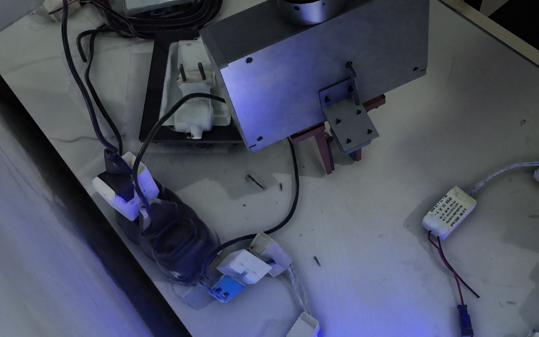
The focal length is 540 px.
- the blue connector seen at 230,287 width, estimated: 21 mm.
- closest between the dark power cord seen at 99,134 and the blue connector seen at 230,287: The dark power cord.
- the white driver box seen at 443,216 depth estimate: 413 mm.
